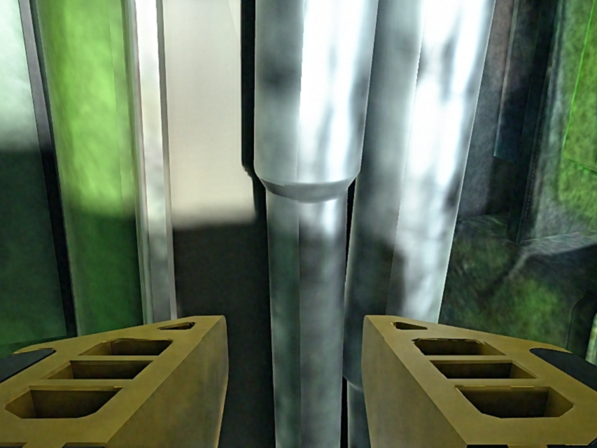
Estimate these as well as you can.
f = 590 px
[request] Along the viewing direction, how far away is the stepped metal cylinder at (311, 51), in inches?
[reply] 4.2 inches
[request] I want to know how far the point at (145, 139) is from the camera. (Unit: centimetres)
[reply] 12.0 centimetres
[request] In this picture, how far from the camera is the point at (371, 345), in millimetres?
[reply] 104 millimetres
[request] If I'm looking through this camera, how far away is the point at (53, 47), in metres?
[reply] 0.144 metres
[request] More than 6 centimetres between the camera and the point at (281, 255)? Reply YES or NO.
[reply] YES
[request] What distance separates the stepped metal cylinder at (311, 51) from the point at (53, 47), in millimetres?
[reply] 73 millimetres
